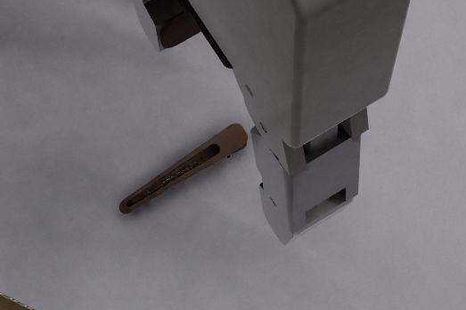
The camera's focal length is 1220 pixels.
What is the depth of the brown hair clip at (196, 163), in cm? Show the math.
Actual size ≈ 8.0 cm
Opposite edges: (122, 212), (245, 131)
Size in pixels = √((245 − 122)² + (212 − 131)²) = 147 px
Depth = focal length × actual size / size in pixels = 1220 × 8.0 / 147 = 66.4 cm
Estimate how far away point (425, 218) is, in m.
0.673
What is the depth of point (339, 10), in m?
0.323
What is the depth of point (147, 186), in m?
0.657
